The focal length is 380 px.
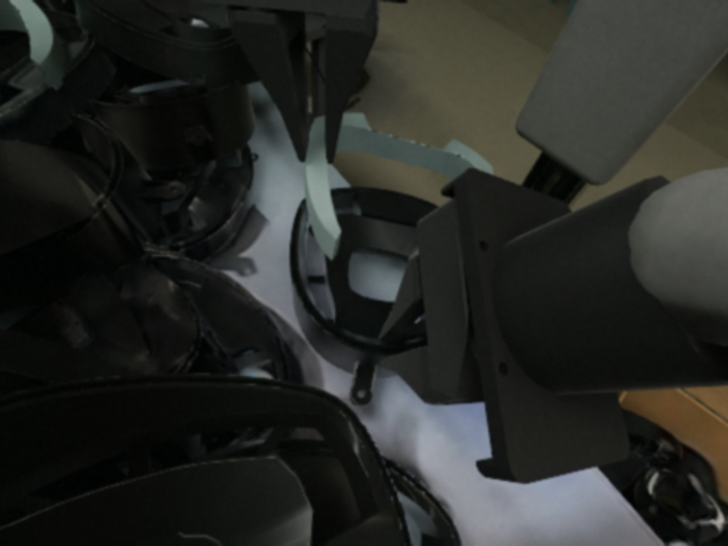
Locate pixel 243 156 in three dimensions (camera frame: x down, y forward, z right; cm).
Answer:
(-9.1, 30.7, -9.5)

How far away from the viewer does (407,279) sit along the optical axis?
0.157 m

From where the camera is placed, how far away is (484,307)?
0.118 m

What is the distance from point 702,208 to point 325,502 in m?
0.142

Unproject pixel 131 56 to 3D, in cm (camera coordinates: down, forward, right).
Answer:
(-13.7, 25.0, -14.8)

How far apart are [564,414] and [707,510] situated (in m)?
0.864

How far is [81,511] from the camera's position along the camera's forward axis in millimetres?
95

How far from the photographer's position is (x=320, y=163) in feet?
0.688

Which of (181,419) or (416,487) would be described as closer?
(181,419)

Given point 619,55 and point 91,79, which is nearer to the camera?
point 91,79

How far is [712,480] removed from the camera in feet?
2.263

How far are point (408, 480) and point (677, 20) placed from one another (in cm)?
52.3

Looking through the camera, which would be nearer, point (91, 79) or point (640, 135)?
point (91, 79)

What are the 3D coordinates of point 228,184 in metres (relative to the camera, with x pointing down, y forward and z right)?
(-0.066, 0.289, -0.100)

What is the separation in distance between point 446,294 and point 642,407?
2.560 feet

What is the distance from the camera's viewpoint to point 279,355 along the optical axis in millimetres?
219

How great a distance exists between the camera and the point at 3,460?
0.298 ft

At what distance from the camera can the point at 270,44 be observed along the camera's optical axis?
6.10 inches

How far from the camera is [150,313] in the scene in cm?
22.3

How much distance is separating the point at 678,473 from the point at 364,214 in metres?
0.884

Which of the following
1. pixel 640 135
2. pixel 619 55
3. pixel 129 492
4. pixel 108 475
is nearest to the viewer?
pixel 129 492

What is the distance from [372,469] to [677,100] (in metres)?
0.547

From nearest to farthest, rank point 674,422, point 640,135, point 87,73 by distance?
point 87,73 → point 640,135 → point 674,422
